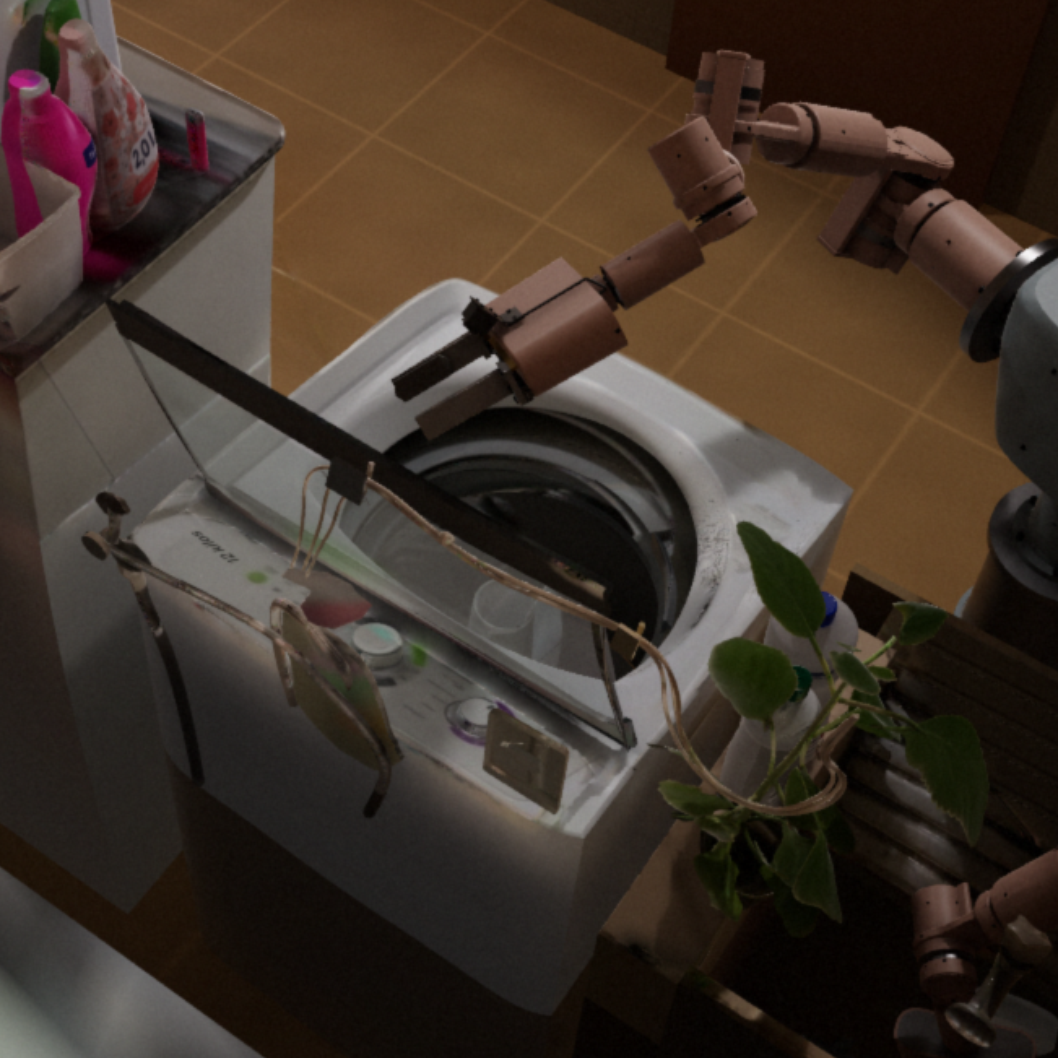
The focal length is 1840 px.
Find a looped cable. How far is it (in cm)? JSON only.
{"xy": [330, 608], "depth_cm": 172.8}
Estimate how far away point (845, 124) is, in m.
2.014
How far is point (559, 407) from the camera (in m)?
2.388
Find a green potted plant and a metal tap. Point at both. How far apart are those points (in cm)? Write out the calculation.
Green potted plant: at (961, 782), depth ~ 156.4 cm
Metal tap: at (971, 1019), depth ~ 152.5 cm
Gap across the image ~ 19.0 cm
Depth gap = 156.4 - 152.5 = 3.9 cm
Distance = sqrt(gap across the image**2 + depth gap**2) = sqrt(19.0**2 + 3.9**2) = 19.4 cm
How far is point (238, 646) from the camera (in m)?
2.014
